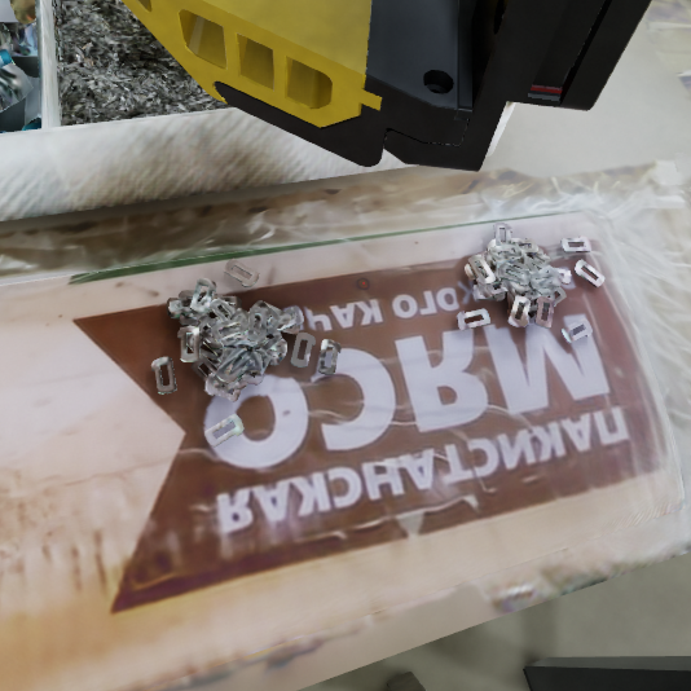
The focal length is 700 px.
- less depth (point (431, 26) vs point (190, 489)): point (431, 26)
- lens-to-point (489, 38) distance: 12 cm
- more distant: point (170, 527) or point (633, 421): point (633, 421)
